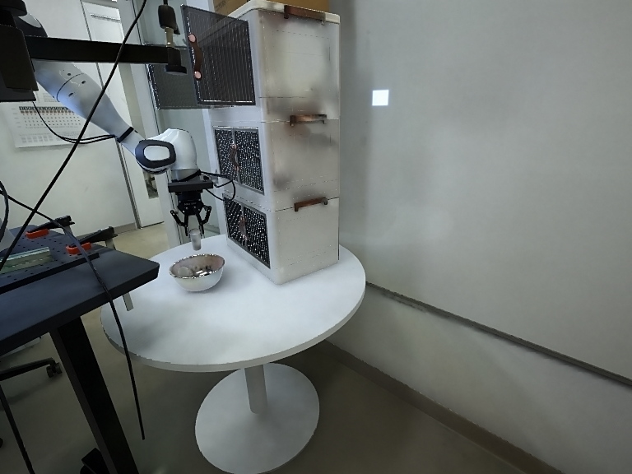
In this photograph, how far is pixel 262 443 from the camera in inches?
49.41

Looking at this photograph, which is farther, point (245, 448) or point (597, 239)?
point (245, 448)

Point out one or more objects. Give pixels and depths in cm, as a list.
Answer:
- office chair [3,376]: 148.8 cm
- steel bowl [211,265]: 114.3 cm

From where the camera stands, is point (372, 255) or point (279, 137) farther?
point (372, 255)

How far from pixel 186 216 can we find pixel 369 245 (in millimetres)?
727

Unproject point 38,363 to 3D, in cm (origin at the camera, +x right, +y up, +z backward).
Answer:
(-144.1, -65.5, -157.7)

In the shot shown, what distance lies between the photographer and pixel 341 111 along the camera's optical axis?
3.916ft

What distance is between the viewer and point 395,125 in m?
1.068

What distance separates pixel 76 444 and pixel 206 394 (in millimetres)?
529

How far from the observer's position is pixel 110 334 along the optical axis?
2.757 feet

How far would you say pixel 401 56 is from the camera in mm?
987

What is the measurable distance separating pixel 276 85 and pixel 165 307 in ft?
2.454

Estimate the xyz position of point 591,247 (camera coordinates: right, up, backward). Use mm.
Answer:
(740, -28, -817)

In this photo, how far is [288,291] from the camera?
3.360 feet

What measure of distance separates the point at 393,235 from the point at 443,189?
267mm

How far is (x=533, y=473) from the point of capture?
1129 mm

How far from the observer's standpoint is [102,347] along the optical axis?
1.829m

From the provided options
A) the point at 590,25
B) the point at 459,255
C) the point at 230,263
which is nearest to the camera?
the point at 590,25
